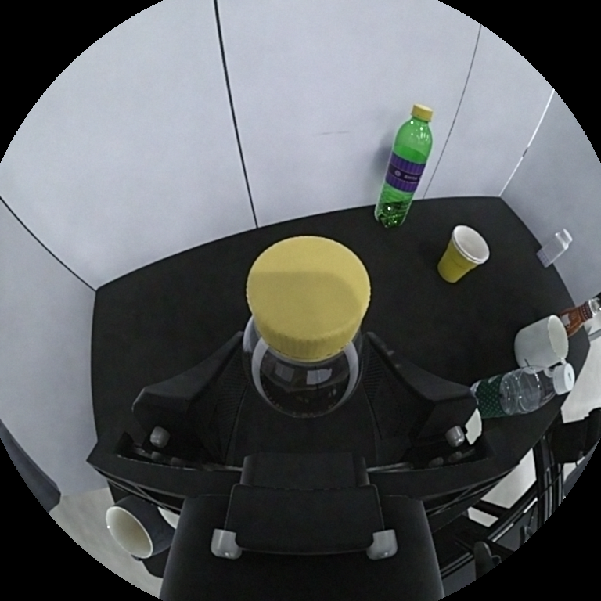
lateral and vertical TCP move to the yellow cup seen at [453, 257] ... Right: 245 mm and up: 15 mm.
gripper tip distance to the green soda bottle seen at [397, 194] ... 338 mm.
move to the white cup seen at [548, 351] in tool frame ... Right: 406 mm, down: 88 mm and forward: 59 mm.
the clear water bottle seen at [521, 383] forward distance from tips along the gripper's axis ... 9 mm.
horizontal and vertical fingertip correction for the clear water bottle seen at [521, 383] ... Right: 249 mm and down: 78 mm.
